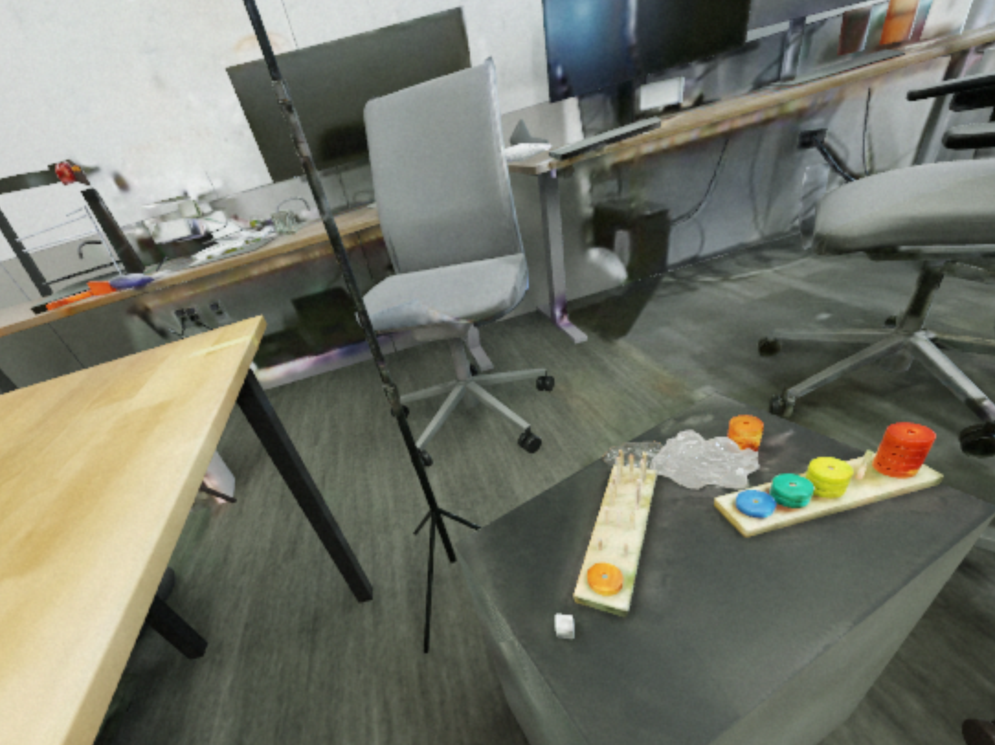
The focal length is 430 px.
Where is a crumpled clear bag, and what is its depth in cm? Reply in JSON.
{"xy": [716, 455], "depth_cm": 53.0}
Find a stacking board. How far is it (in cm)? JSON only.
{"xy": [863, 479], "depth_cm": 48.2}
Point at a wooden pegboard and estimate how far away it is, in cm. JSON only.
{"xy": [632, 509], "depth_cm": 52.8}
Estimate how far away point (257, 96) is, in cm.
150.2
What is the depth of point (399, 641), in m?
1.02
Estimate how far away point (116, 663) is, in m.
0.25
